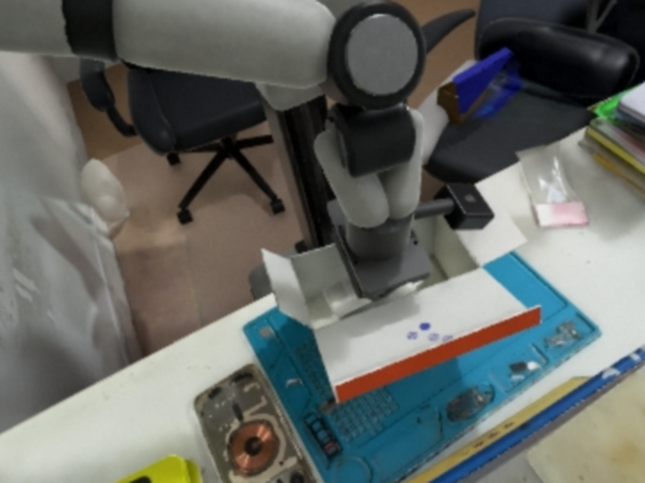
Estimate the camera's range to pixel x=548, y=402.
16.2 inches

If I'm looking through this camera, how far away is pixel x=555, y=118?
47.0 inches

Compare pixel x=224, y=121 with pixel x=313, y=448: which one is closer to the camera?
pixel x=313, y=448

What is the distance between the camera and pixel x=477, y=258?
17.6 inches

For pixel x=496, y=98 and pixel x=294, y=79, whose distance to the camera is larger?
pixel x=496, y=98

What is the true 3D distance from pixel x=294, y=79 to pixel x=224, y=121?
48.8 inches

